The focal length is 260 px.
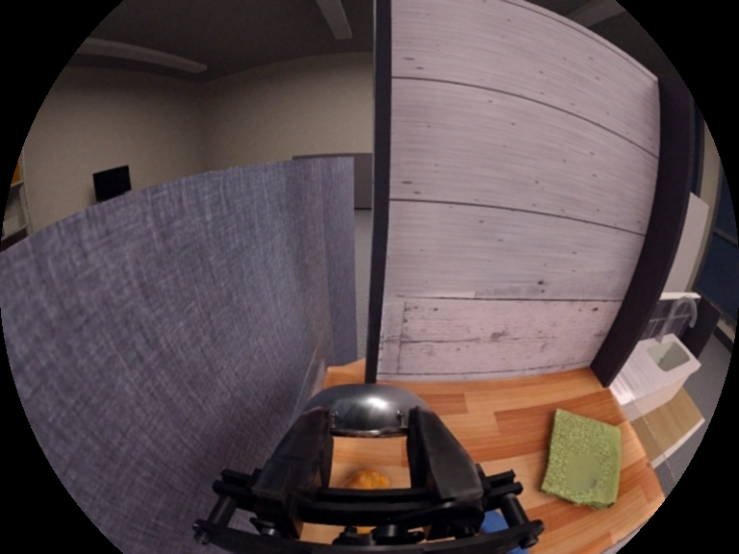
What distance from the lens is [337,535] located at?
0.417ft

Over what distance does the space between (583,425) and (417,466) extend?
0.274 m

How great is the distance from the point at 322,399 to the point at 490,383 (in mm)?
236

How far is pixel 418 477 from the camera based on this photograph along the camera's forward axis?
66mm

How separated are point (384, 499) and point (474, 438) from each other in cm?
20.6

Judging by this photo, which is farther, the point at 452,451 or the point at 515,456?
the point at 515,456

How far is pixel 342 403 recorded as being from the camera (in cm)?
12.0

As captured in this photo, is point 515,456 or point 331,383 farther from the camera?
point 331,383

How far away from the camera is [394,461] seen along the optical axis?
0.636ft

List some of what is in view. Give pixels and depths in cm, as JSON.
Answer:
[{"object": "green folded cloth", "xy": [575, 437], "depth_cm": 17.2}]

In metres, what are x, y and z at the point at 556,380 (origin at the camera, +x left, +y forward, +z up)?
(-0.252, 0.259, -0.139)

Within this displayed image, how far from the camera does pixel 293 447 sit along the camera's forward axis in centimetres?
7.0

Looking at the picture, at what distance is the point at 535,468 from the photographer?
162 millimetres

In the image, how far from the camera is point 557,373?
269mm

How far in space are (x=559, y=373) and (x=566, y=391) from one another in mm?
34

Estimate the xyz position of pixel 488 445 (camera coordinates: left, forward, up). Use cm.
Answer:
(-11.9, 19.8, -16.9)

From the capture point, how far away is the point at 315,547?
3.4 cm

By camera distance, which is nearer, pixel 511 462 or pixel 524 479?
pixel 524 479
